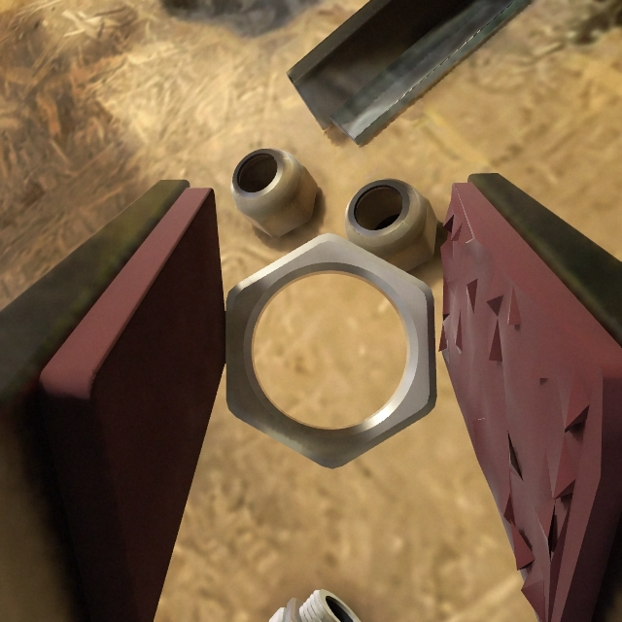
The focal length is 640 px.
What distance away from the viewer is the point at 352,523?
0.672 feet

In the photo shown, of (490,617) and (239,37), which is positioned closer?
(490,617)

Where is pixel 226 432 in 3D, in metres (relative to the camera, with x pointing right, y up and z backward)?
(-0.031, -0.045, -0.235)

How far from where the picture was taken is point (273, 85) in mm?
289

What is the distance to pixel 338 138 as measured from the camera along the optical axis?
10.37 inches

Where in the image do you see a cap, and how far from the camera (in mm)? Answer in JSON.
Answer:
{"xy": [407, 230], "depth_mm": 210}

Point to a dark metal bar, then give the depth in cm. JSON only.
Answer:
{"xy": [439, 33], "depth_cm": 25.5}

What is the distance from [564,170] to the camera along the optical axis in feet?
0.719

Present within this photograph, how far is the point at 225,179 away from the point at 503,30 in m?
0.128

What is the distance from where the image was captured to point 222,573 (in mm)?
216

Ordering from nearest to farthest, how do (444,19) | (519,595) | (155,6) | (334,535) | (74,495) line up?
(74,495), (519,595), (334,535), (444,19), (155,6)

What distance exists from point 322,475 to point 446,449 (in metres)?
0.043

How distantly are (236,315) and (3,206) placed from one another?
12.03 inches

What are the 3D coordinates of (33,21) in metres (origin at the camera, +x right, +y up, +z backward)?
(-0.169, 0.176, -0.390)

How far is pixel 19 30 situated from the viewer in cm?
39.3

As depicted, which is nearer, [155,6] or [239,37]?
[239,37]

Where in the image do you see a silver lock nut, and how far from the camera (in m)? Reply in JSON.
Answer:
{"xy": [255, 300], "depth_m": 0.078}

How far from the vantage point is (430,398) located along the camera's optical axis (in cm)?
7.7

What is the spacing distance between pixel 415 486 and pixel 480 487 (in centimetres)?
2.0

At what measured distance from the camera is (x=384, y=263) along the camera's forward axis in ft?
0.258
